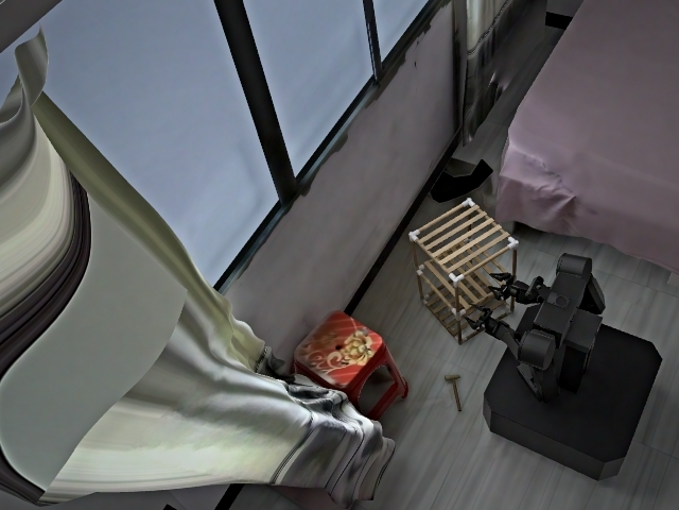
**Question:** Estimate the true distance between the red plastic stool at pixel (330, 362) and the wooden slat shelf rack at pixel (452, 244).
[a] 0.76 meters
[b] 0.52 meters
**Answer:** [a] 0.76 meters

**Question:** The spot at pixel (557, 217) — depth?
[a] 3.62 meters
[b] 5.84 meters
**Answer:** [a] 3.62 meters

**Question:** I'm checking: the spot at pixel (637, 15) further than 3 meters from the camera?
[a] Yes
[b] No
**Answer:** [a] Yes

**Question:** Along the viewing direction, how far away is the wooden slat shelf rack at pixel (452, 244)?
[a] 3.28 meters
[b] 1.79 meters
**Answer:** [a] 3.28 meters

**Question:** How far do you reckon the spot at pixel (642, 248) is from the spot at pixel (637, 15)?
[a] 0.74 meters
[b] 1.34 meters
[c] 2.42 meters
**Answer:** [b] 1.34 meters

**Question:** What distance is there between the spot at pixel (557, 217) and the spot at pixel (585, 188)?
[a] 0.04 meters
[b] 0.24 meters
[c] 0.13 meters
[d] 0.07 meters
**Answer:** [b] 0.24 meters

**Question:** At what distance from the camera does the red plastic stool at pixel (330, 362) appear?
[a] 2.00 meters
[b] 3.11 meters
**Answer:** [b] 3.11 meters

